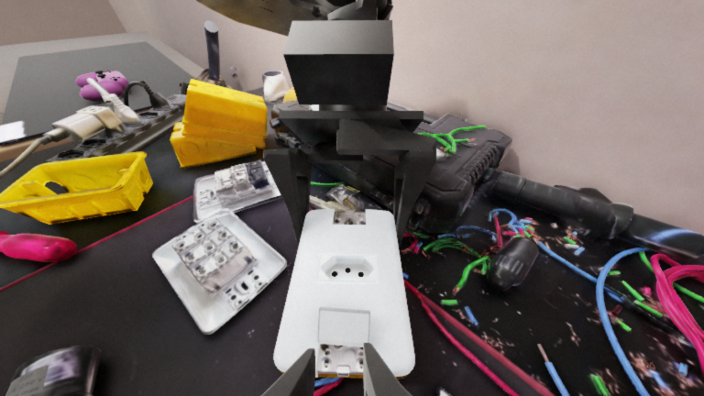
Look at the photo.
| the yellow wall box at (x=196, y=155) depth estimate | 32.7 cm |
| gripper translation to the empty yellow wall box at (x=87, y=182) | 33.6 cm left, 7.0 cm up, 20.1 cm forward |
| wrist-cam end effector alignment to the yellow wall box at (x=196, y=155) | 22.6 cm left, 11.0 cm up |
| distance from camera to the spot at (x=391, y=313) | 13.2 cm |
